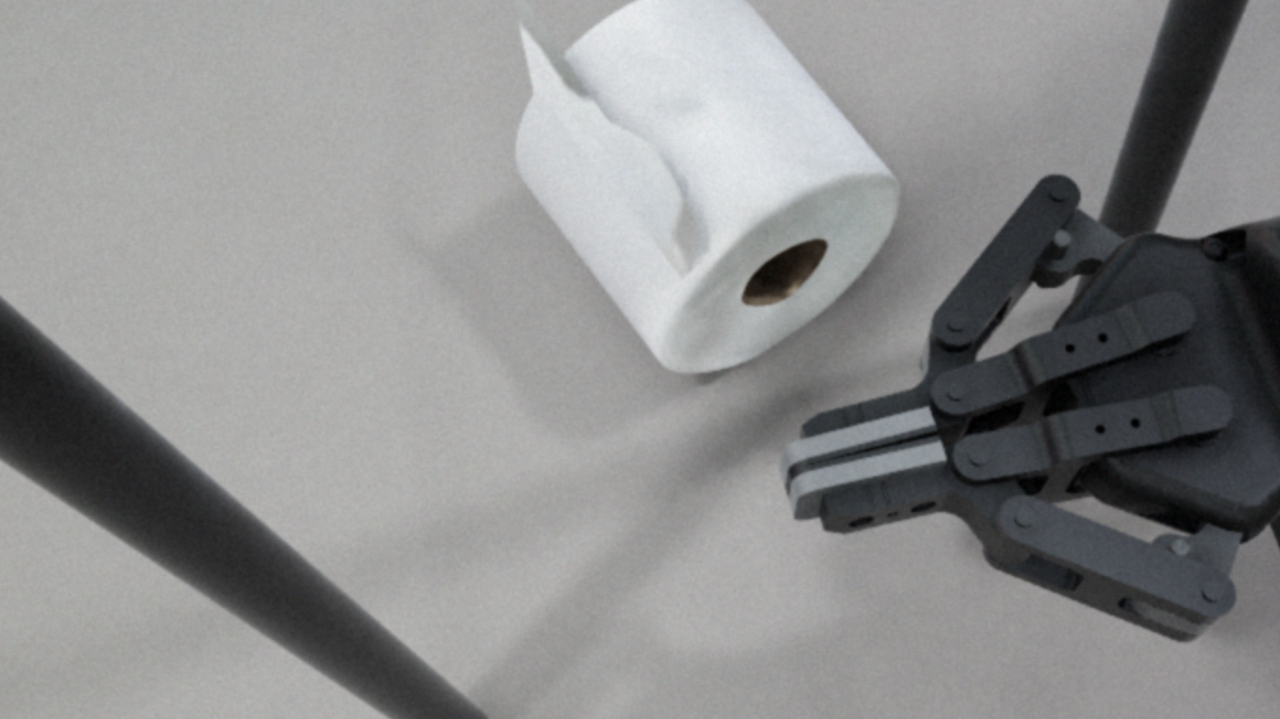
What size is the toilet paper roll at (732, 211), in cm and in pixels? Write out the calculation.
Physical size ≈ 14.9 cm
Opposite edges: (593, 26), (813, 317)
Size in pixels = √((813 − 593)² + (317 − 26)²) = 365 px
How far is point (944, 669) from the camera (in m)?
0.62
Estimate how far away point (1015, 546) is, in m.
0.39
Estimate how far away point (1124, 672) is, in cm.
62.3
